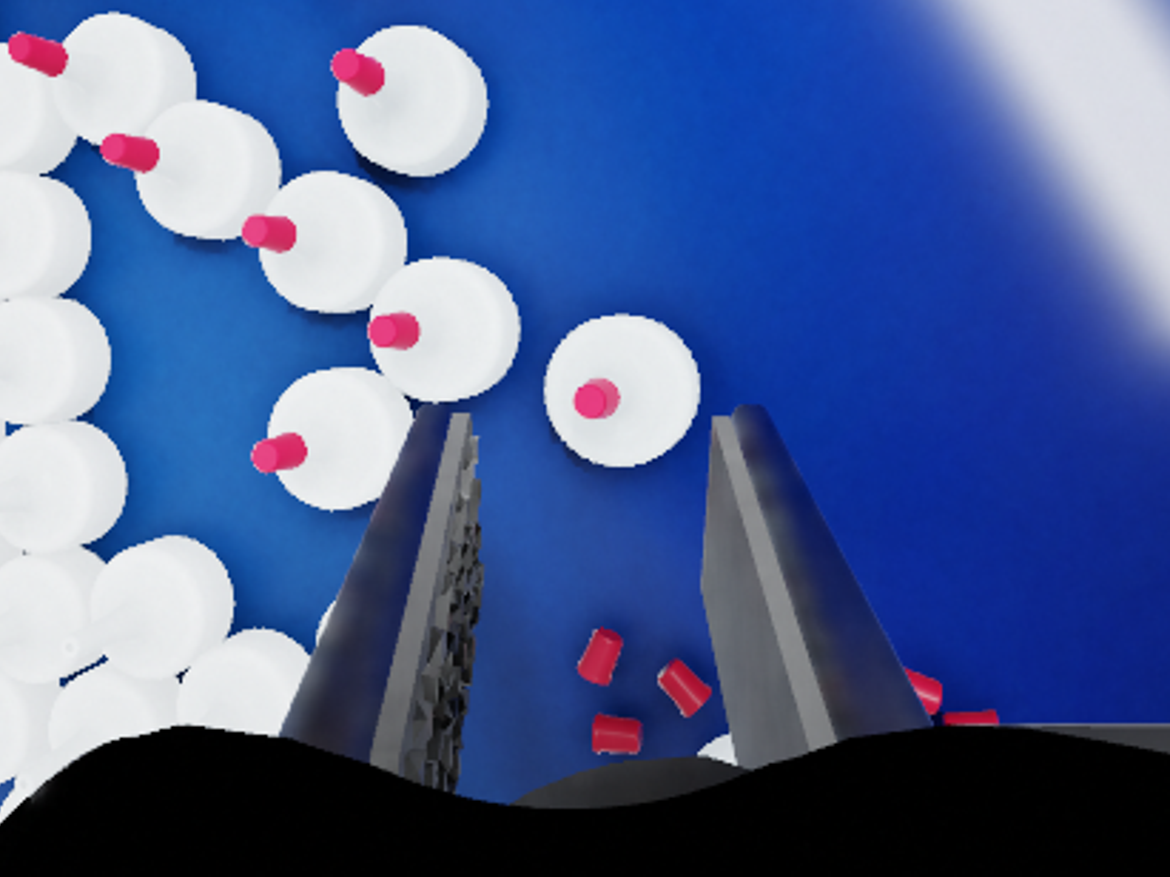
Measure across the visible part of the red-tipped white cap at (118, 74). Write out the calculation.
True span ≈ 3.4 cm
Edge pixels: (62, 114), (172, 37)
Apparent span = √((172 − 62)² + (114 − 37)²) = 134 px
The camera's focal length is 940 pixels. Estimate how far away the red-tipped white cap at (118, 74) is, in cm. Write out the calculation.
Distance = focal length × true span ÷ apparent span = 940 × 3.4 ÷ 134 = 23.9 cm
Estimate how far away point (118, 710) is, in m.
0.23
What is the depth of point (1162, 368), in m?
0.19
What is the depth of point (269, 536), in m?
0.24
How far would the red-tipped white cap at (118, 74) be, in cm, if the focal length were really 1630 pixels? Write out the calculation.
Distance = focal length × true span ÷ apparent span = 1630 × 3.4 ÷ 134 = 41.4 cm
